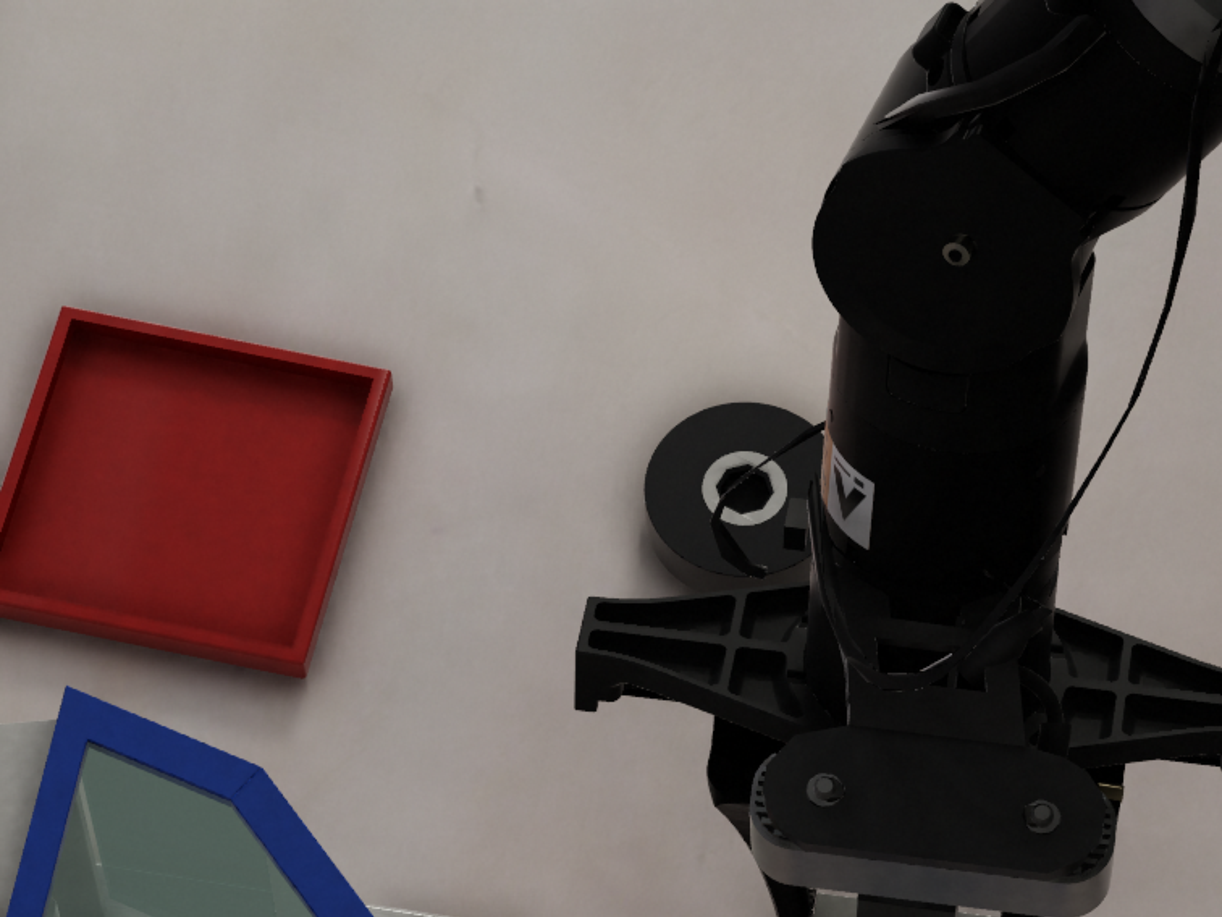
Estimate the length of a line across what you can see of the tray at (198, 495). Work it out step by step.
Physical size ~ 9.1 cm
Opposite edges: (11, 456), (352, 525)
Apparent size = sqrt((352 - 11)**2 + (525 - 456)**2) = 348 px
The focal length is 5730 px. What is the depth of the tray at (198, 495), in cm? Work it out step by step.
Distance = focal length * physical size / apparent size = 5730 * 9.1 / 348 = 149.8 cm
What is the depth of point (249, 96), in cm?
155.2
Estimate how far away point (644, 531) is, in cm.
149.0
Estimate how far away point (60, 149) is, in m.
1.543
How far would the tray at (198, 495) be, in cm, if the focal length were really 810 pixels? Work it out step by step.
Distance = focal length * physical size / apparent size = 810 * 9.1 / 348 = 21.2 cm
